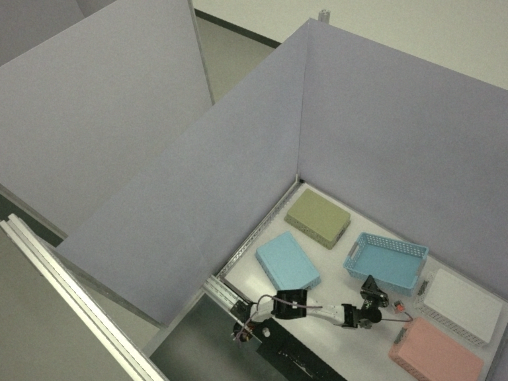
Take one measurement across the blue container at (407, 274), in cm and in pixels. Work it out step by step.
Real size ≈ 30.1 cm
Edges: (351, 248), (421, 273)
Size in the image = √((421 - 351)² + (273 - 248)²) = 74 px
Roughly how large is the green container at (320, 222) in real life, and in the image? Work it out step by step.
Real size ≈ 29.5 cm
Edges: (295, 202), (343, 234)
Size in the image = √((343 - 295)² + (234 - 202)²) = 58 px
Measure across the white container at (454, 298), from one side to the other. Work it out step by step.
Real size ≈ 21.5 cm
Edges: (446, 328), (471, 285)
Size in the image = √((471 - 446)² + (328 - 285)²) = 50 px
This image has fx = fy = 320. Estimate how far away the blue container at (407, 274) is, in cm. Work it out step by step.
Depth = focal length · real size / size in the image = 320 · 30.1 / 74 = 130.2 cm
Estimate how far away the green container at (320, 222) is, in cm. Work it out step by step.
Depth = focal length · real size / size in the image = 320 · 29.5 / 58 = 162.8 cm
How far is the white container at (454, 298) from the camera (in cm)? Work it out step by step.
Depth = focal length · real size / size in the image = 320 · 21.5 / 50 = 137.6 cm
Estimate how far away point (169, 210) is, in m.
0.99
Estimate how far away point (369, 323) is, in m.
1.15
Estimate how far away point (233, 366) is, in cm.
137.5
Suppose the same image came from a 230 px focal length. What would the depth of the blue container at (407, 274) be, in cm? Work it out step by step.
Depth = focal length · real size / size in the image = 230 · 30.1 / 74 = 93.6 cm
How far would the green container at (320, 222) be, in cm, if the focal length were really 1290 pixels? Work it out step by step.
Depth = focal length · real size / size in the image = 1290 · 29.5 / 58 = 656.1 cm
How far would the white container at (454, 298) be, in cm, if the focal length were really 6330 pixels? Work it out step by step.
Depth = focal length · real size / size in the image = 6330 · 21.5 / 50 = 2721.9 cm
